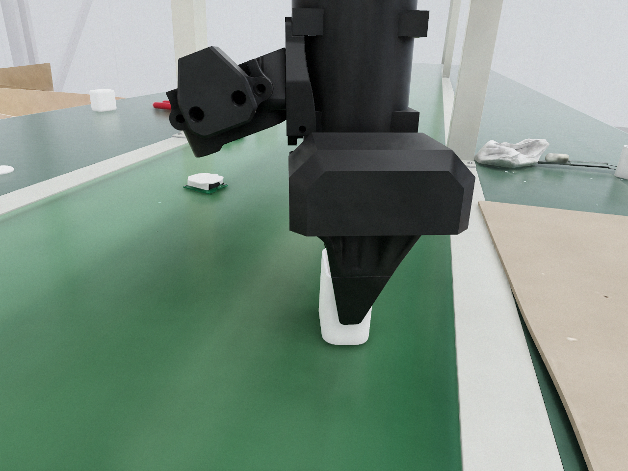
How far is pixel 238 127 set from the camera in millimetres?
201

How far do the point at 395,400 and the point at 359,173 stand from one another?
0.128 metres

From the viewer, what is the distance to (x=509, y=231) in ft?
1.339

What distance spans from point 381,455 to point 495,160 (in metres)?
0.538

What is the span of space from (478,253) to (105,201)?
14.05 inches

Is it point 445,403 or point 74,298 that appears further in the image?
point 74,298

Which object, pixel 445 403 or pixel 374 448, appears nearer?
pixel 374 448

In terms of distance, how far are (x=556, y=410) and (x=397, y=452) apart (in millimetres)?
84

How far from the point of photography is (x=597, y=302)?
0.299 meters

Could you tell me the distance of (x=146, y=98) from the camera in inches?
45.18

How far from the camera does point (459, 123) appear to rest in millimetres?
647

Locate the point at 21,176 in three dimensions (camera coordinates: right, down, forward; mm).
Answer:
(-330, -66, 509)

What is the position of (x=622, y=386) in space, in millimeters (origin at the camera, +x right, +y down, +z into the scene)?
(152, 74, 222)

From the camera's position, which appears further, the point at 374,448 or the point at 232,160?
the point at 232,160

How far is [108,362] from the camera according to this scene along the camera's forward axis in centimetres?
23.3

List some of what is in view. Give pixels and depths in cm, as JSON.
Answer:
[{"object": "circuit board", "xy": [208, 182], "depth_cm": 48.4}, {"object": "small off-white cylinder", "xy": [562, 157], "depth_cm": 65.1}]

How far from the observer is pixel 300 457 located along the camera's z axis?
0.608 ft

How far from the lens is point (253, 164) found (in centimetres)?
61.0
